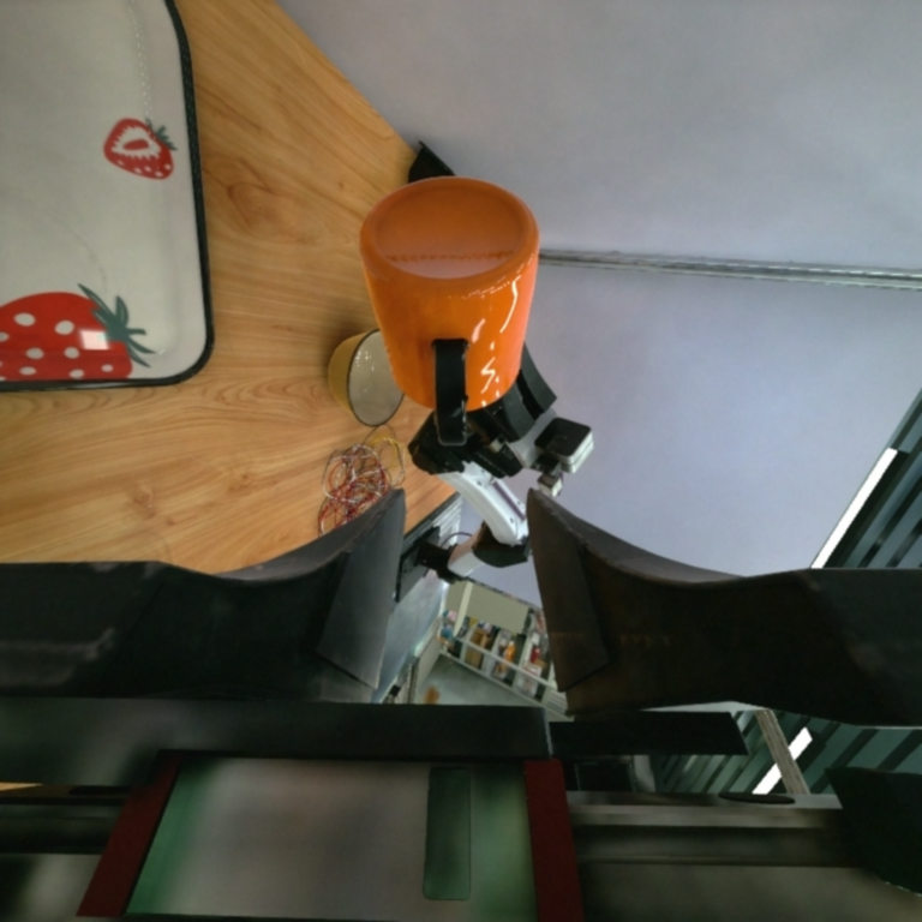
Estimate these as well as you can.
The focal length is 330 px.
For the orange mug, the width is 8 cm.
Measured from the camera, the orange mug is 13 cm away.
